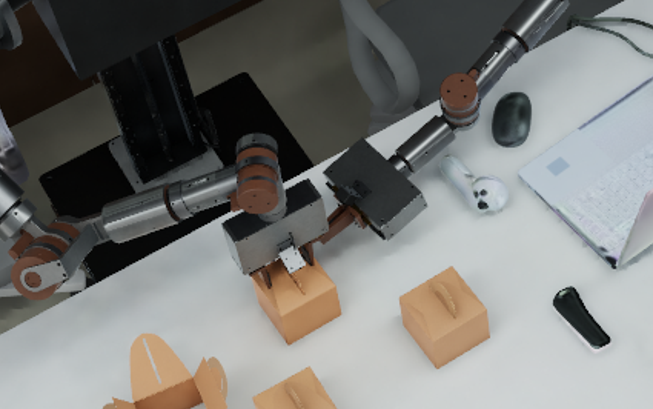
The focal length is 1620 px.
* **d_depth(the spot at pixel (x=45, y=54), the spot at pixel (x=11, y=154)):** 0.66 m.
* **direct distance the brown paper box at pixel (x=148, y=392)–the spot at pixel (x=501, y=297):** 0.55 m.
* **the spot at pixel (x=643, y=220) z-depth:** 2.32 m.
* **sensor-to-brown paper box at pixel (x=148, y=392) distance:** 2.36 m.
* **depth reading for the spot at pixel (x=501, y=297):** 2.48 m.
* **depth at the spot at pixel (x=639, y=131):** 2.60 m.
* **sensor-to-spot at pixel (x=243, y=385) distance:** 2.45 m.
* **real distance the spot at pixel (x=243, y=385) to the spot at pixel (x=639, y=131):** 0.75 m.
